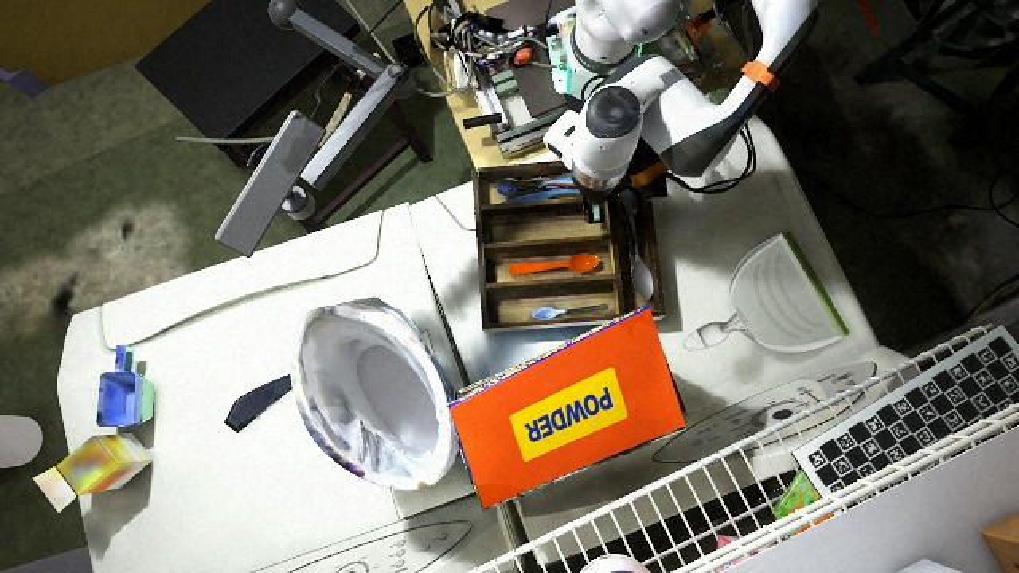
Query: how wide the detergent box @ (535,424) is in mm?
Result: 157 mm
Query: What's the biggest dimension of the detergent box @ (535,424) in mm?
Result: 284 mm
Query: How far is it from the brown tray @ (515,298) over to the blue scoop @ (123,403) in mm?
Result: 699 mm
